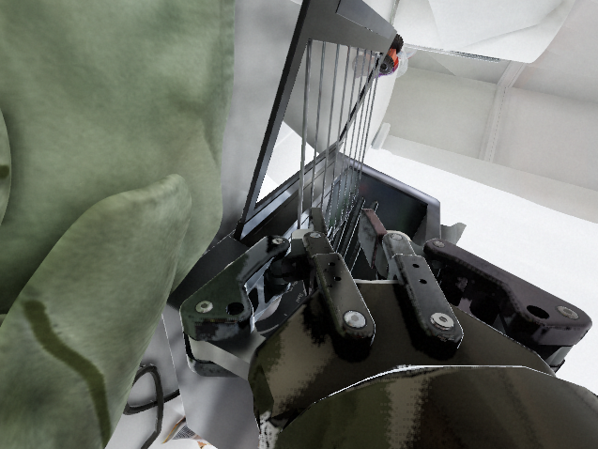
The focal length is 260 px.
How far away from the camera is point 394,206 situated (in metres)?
0.405

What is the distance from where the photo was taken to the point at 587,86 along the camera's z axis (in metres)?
1.098

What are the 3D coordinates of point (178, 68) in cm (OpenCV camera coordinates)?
(-6.2, -8.0, 13.4)

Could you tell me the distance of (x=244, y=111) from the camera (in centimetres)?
20.6

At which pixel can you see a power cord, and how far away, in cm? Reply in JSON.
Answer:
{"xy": [146, 406], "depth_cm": 22.1}

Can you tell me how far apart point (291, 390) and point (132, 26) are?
14.6 cm

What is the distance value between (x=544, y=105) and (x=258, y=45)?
4.963 feet

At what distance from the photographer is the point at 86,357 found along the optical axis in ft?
0.310

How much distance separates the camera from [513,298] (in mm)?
91

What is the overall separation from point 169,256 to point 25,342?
4.9 centimetres

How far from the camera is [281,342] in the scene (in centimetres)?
7.5

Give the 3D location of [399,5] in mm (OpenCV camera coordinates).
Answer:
(195, -426, 507)

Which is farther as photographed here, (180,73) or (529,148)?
(529,148)

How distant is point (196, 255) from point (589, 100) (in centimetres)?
173.0

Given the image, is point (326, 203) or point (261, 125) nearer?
point (261, 125)

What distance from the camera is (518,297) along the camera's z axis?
91 millimetres

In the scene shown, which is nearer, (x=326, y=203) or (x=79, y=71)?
(x=79, y=71)

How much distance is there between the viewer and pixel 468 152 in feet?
3.470
